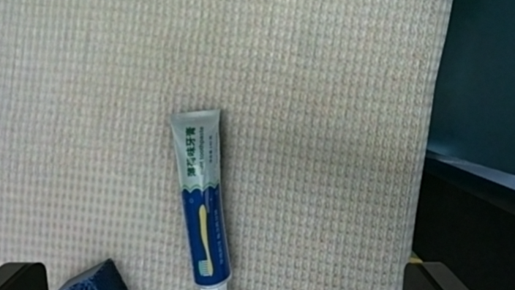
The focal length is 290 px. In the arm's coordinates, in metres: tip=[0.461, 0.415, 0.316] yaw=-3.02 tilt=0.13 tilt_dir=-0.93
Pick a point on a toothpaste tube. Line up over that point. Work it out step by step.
Toothpaste tube: pixel (203, 130)
Spot straight below the gripper: (258, 139)
Gap right in the image ≈ -0.055 m
Gap up in the image ≈ 0.012 m
Image right, in the arm's axes = (cos(yaw), sin(yaw)) = (cos(-3.02), sin(-3.02)) = (-0.993, -0.121)
Image up, in the arm's axes = (-sin(yaw), cos(yaw)) = (0.121, -0.993)
Move = gap right × image right + gap up × image up = -0.055 × (-0.993, -0.121) + 0.012 × (0.121, -0.993) = (0.056, -0.005) m
New position = tip + move = (0.461, 0.415) + (0.056, -0.005) = (0.517, 0.410) m
Distance to move = √(0.056² + (-0.005)²) = 0.056 m
Lined up already (within 0.02 m)? 0.056 ≥ 0.02, so no
